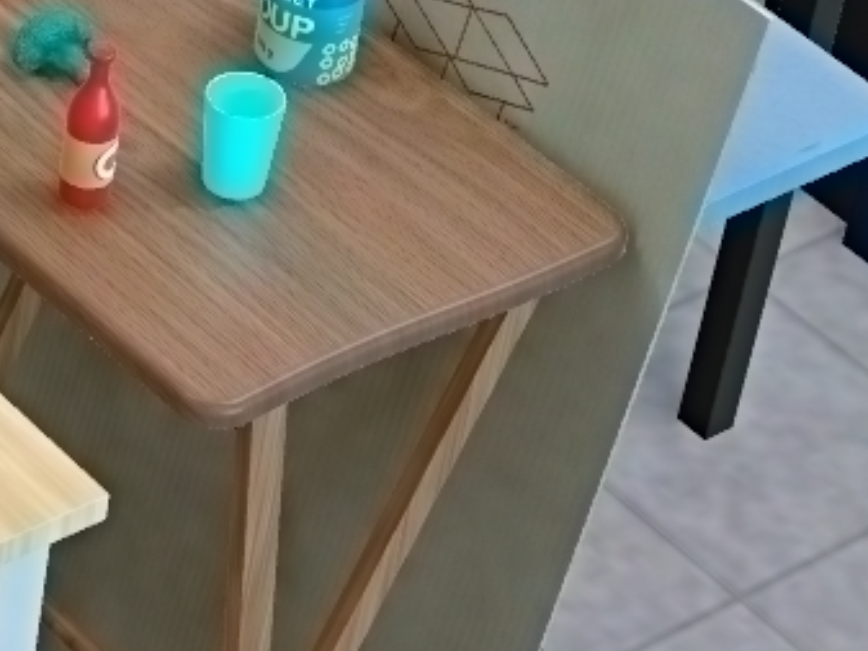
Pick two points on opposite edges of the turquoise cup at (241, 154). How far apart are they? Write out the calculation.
True span ≈ 7.7 cm
Edges: (238, 200), (247, 72)
Span in pixels = √((247 - 238)² + (200 - 72)²) = 128 px
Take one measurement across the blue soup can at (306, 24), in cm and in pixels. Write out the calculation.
True span ≈ 6.3 cm
Edges: (257, 16), (357, 33)
Span in pixels = √((357 - 257)² + (33 - 16)²) = 101 px
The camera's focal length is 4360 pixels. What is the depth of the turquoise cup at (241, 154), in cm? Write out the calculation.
Distance = focal length × true span / span in pixels = 4360 × 7.7 / 128 = 262.3 cm
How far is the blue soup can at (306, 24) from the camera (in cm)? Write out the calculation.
Distance = focal length × true span / span in pixels = 4360 × 6.3 / 101 = 272.0 cm
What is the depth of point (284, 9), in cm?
270.6
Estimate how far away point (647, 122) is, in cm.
265.0
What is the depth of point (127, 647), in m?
3.11
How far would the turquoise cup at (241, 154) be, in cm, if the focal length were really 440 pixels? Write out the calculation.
Distance = focal length × true span / span in pixels = 440 × 7.7 / 128 = 26.5 cm
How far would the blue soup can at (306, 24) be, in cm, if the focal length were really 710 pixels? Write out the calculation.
Distance = focal length × true span / span in pixels = 710 × 6.3 / 101 = 44.3 cm
